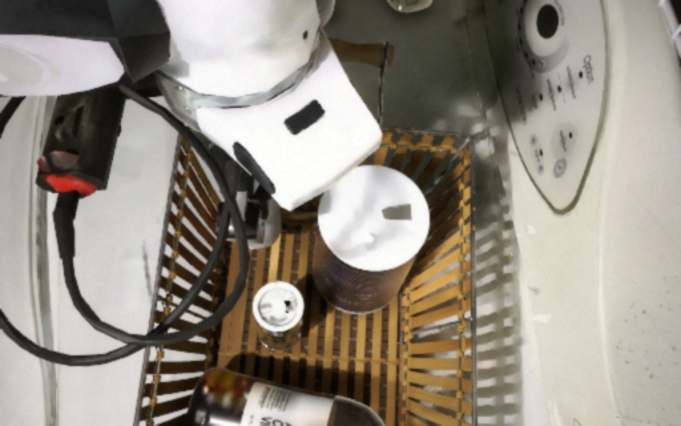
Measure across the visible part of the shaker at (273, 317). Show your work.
True size ≈ 3.8 cm
Endpoints: (255, 321), (303, 311)
Size in pixels = √((303 - 255)² + (321 - 311)²) = 49 px
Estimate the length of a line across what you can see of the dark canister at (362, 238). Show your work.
True size ≈ 8.3 cm
Endpoints: (315, 234), (422, 245)
Size in pixels = √((422 - 315)² + (245 - 234)²) = 108 px
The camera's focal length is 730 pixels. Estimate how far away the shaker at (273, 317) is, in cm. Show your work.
Distance = focal length · true size / size in pixels = 730 · 3.8 / 49 = 56.6 cm
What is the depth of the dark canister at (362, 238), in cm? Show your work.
Distance = focal length · true size / size in pixels = 730 · 8.3 / 108 = 56.1 cm
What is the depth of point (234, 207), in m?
0.383
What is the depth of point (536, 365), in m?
0.669
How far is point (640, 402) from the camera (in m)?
0.589
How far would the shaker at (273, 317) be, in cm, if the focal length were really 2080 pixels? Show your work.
Distance = focal length · true size / size in pixels = 2080 · 3.8 / 49 = 161.3 cm
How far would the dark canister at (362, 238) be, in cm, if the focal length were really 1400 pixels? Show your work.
Distance = focal length · true size / size in pixels = 1400 · 8.3 / 108 = 107.6 cm
